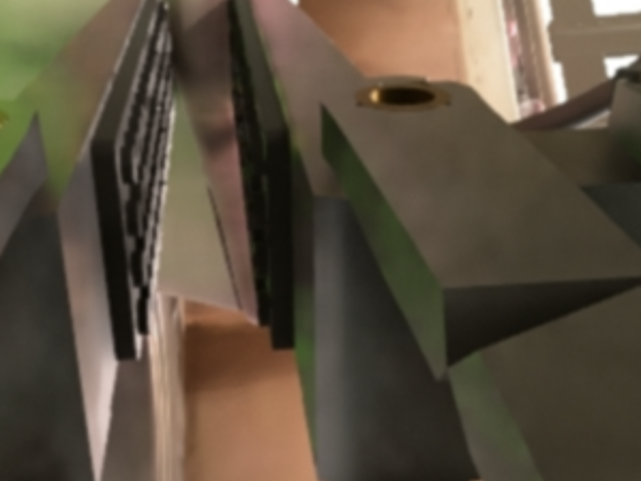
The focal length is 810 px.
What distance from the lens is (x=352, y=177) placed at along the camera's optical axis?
4.4 cm

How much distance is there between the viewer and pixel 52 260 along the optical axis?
48mm

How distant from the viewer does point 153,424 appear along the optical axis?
0.509 meters

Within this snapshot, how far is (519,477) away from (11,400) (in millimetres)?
38

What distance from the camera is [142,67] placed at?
0.087 meters

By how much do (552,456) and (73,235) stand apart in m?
0.038

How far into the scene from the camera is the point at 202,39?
0.125 metres

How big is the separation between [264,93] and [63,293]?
0.030 meters

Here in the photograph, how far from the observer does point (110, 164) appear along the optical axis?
0.061m

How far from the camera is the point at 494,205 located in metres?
0.036

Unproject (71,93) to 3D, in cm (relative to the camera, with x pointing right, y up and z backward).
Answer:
(-2.2, 1.3, -7.0)

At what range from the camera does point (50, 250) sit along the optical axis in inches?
1.88

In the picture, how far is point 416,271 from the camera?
0.109 feet

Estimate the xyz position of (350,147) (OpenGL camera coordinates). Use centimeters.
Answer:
(0.2, 0.5, -4.4)

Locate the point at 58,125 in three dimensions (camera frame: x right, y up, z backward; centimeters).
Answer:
(-2.1, 0.9, -6.1)
